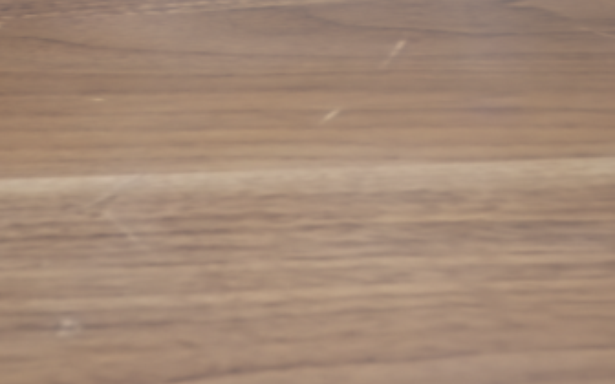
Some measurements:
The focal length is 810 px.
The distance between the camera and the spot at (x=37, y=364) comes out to 6.1 inches.
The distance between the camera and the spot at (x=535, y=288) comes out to 6.2 inches.
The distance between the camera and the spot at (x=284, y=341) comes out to 6.0 inches.
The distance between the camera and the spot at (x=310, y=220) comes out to 7.0 inches.
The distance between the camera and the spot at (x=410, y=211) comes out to 7.0 inches.
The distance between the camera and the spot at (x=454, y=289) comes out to 6.2 inches.
